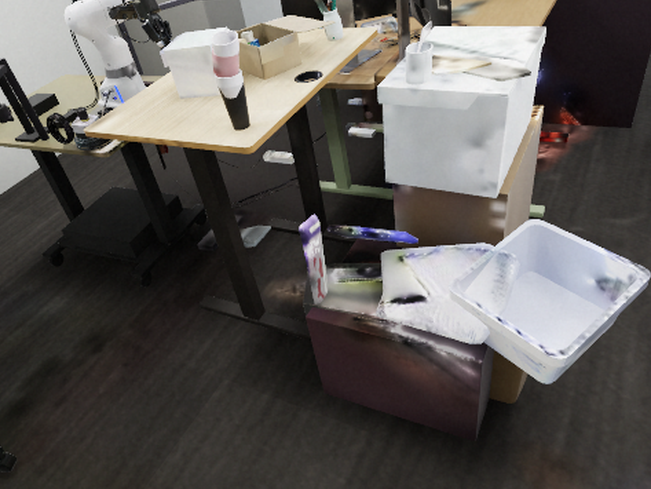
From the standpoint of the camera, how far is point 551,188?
263.3cm

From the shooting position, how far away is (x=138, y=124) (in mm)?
1645

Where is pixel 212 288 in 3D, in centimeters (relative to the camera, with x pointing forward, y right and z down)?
(241.4, -53.6, 21.0)

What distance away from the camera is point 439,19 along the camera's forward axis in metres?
1.938

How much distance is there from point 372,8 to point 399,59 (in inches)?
10.91

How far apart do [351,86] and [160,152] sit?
833mm

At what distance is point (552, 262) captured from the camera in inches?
58.54

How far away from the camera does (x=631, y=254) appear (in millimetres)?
2199

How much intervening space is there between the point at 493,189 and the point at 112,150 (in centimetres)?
133.3

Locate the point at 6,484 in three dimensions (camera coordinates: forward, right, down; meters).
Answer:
(1.741, -1.142, 0.856)

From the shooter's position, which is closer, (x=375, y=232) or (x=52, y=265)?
(x=375, y=232)

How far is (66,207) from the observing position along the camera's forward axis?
2.716 m

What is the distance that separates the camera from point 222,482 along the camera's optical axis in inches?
64.66

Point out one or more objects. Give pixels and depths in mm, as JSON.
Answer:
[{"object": "large white storage box", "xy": [482, 143], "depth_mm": 1410}, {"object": "black cup", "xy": [237, 120], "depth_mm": 1465}, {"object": "brown cardboard box", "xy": [264, 62], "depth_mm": 1725}, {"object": "white mug", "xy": [420, 65], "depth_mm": 1381}]

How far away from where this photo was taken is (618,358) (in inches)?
71.46

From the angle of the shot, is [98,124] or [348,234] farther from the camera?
[98,124]

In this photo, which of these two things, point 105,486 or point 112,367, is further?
point 112,367

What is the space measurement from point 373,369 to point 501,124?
2.648 ft
